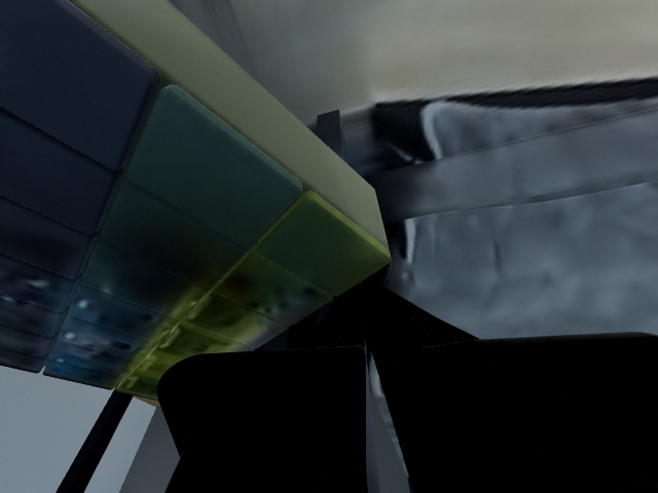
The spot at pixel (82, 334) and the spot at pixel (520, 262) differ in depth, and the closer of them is the spot at pixel (82, 334).
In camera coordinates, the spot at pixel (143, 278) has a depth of 8 cm.
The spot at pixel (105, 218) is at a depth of 7 cm.
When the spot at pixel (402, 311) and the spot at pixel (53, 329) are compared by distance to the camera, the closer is the spot at pixel (402, 311).
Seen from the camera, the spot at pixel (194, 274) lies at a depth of 8 cm.
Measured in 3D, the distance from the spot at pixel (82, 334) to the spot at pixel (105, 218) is 6 cm.
